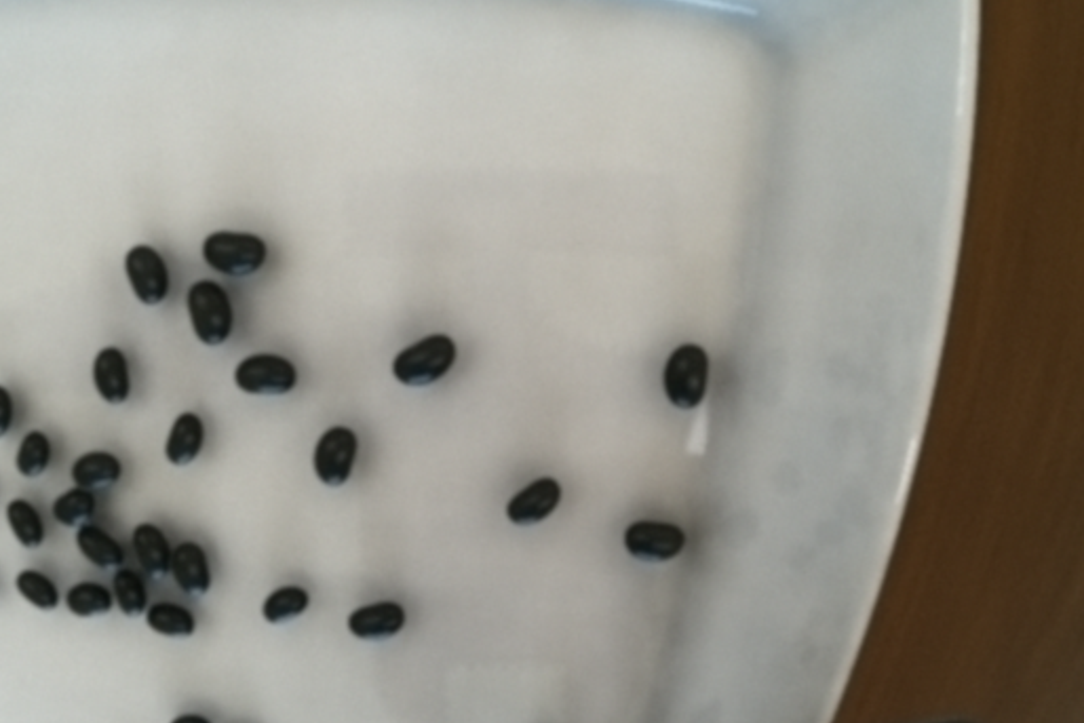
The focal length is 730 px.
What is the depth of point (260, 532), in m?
0.11
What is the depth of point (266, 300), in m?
0.10
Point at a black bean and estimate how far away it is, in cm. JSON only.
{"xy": [652, 536], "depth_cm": 11.0}
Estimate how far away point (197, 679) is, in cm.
12.1
